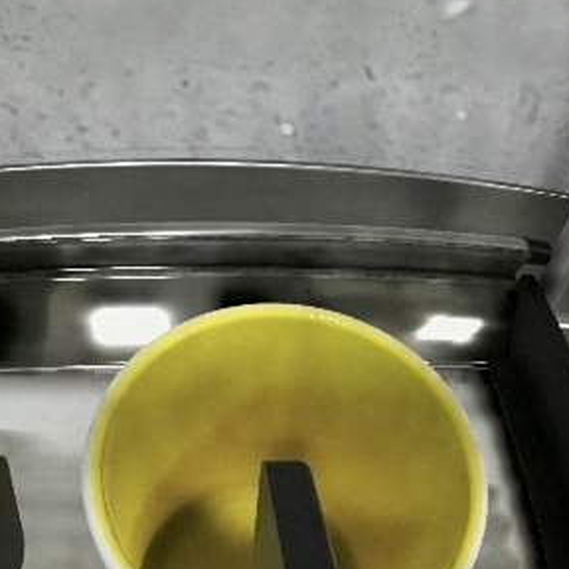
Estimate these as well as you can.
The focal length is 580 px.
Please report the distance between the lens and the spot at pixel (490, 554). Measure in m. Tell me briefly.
0.201m, roughly.
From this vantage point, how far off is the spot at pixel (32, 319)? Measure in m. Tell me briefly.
About 0.231m from the camera.
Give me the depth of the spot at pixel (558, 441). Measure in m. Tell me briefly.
Its depth is about 0.225m.
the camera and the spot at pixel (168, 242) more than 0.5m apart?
nope
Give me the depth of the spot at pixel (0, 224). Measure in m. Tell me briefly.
0.285m.
